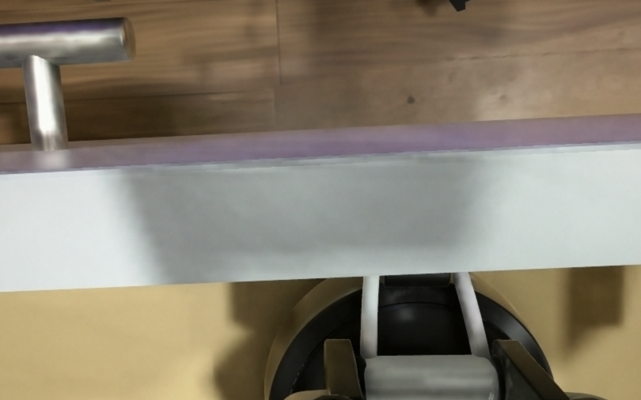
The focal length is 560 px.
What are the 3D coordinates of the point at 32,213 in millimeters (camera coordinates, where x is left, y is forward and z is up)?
(45, 86, -2)

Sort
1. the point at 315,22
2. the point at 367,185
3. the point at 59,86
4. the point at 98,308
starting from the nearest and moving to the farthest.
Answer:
the point at 367,185, the point at 59,86, the point at 98,308, the point at 315,22

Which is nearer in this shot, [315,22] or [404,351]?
[404,351]

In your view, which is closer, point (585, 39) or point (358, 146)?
point (358, 146)

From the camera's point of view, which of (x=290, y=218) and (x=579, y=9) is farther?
(x=579, y=9)

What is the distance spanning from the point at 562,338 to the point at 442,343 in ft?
0.261

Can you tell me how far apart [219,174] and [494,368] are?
0.103 m

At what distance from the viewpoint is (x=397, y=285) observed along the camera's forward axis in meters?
0.170

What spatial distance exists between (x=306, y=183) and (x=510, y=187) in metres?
0.031

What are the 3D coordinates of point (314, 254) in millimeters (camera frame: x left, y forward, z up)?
(1, 88, -8)

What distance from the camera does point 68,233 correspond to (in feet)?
0.285

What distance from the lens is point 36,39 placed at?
14.9 cm

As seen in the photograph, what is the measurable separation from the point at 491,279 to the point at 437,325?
57mm

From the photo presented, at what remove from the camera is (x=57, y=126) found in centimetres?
15.6

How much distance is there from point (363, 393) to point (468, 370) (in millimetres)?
29

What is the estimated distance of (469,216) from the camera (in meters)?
0.087

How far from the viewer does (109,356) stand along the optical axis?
21.9 centimetres

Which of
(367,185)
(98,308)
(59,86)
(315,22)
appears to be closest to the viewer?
(367,185)

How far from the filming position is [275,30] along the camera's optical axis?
937 mm

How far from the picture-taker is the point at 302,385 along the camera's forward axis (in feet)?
0.567

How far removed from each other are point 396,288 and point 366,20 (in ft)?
2.728

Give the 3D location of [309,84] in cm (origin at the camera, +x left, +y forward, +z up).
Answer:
(2.0, 95.1, 19.4)

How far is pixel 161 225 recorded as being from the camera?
3.41 inches
